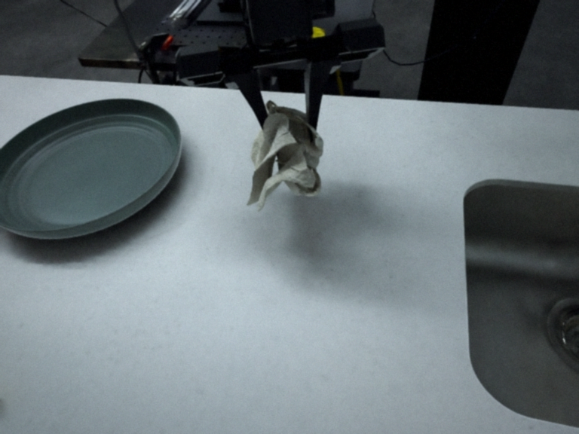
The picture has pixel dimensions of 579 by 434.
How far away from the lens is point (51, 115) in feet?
1.91

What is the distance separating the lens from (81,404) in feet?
1.15

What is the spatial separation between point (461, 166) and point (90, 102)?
520mm

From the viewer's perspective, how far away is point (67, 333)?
1.297ft

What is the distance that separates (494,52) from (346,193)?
3.633 ft

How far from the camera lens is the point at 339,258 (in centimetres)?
42.5

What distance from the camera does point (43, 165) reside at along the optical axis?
559mm

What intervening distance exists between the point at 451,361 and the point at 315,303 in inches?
5.05

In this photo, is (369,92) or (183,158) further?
(369,92)

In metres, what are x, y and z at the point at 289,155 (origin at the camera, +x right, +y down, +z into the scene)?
(0.000, -0.059, 0.393)

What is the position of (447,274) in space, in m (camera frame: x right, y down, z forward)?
(0.156, 0.057, 0.402)

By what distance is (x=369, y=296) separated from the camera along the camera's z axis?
39.4 cm

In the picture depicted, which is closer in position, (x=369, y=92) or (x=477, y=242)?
(x=477, y=242)

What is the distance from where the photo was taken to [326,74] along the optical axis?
0.37 metres

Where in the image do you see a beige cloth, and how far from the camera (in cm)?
(295, 146), 37.1 cm

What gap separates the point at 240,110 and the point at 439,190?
12.36 inches

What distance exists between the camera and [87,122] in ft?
1.97

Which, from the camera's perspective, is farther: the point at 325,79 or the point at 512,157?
the point at 512,157

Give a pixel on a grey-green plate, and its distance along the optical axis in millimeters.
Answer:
(109,146), 574 millimeters
